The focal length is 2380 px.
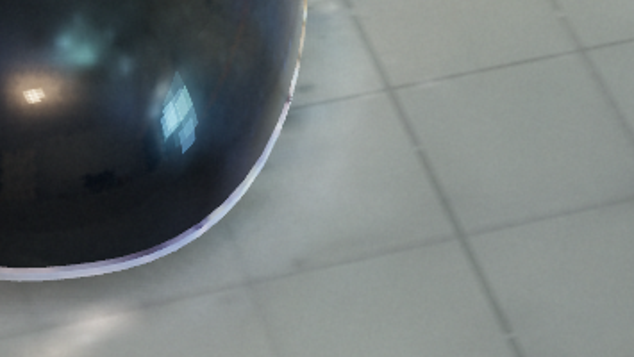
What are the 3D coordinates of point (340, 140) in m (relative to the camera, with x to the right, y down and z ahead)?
(0.003, -0.005, 0.289)

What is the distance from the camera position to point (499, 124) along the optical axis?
29.2cm

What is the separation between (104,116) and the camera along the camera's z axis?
0.846 feet

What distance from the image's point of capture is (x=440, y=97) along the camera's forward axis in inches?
11.61

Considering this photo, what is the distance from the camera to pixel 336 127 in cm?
29.1

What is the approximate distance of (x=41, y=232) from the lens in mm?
261

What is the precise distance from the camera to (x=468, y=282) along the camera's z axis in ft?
0.899

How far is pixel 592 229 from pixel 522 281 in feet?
0.040

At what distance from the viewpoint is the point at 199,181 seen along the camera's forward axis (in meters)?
0.266

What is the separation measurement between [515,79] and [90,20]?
0.063 m

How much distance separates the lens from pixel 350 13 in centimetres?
30.5

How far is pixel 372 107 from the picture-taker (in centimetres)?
29.3

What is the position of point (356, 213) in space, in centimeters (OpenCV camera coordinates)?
(0.5, 0.4, 28.1)

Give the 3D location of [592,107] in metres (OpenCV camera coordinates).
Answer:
(0.034, -0.009, 0.294)
